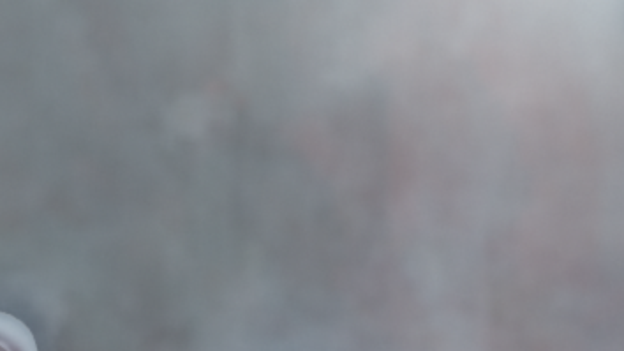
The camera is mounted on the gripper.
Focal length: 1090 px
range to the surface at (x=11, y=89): 9.7 centimeters
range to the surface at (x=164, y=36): 9.5 centimeters
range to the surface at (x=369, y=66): 9.5 centimeters
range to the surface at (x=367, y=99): 9.7 centimeters
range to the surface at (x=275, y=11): 9.3 centimeters
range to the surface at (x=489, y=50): 9.4 centimeters
